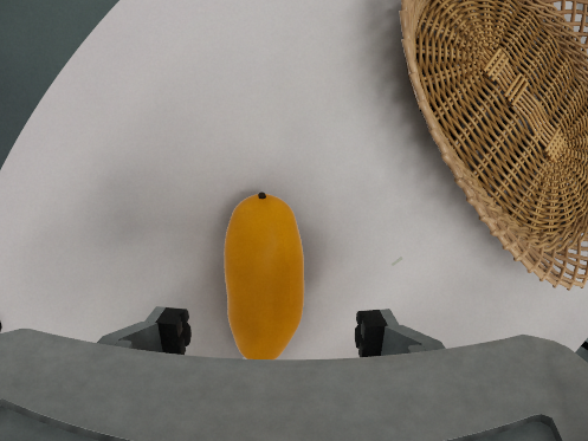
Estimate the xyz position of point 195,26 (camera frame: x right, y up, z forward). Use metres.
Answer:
(-0.071, 0.140, 0.207)

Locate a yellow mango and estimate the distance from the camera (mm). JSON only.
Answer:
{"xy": [257, 293], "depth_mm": 204}

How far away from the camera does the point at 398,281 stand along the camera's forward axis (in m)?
0.257

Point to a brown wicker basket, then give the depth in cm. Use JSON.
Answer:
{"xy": [585, 163], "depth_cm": 23.1}

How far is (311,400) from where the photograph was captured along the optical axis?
0.245 feet

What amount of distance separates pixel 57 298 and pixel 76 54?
216 millimetres

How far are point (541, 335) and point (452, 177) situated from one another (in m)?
0.221

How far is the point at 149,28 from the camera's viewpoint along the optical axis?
0.205 metres

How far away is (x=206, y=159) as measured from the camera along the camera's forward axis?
0.229 meters

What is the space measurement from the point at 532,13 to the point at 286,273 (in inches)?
11.79

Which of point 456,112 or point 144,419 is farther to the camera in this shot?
point 456,112

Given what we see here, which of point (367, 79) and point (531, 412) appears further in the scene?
point (367, 79)

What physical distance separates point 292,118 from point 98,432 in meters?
0.211

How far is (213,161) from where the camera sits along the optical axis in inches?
9.06

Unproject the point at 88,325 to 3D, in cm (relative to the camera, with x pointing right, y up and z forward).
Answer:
(-18.8, -9.9, 25.8)

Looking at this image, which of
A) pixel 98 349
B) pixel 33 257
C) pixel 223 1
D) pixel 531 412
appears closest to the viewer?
pixel 531 412

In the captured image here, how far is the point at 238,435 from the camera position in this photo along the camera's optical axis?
6.3 cm

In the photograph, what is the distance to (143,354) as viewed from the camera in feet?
0.295

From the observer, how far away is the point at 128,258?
244 mm
